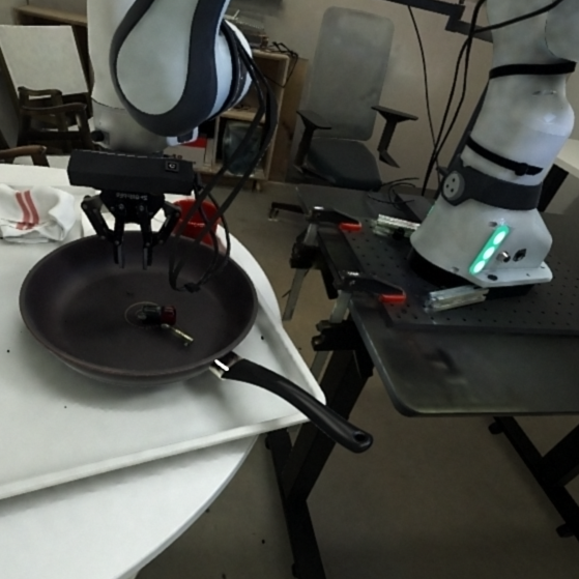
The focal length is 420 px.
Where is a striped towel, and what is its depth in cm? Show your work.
Position in the image: (49, 218)
Opposite edges: (24, 243), (28, 190)
Size in the image = √((28 − 24)² + (243 − 190)²) = 53 px
Actual size ≈ 9.5 cm
Distance = focal length × actual size ÷ size in the image = 420 × 9.5 ÷ 53 = 75.3 cm
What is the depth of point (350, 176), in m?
2.020
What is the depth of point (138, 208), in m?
0.562
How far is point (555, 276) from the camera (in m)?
0.753
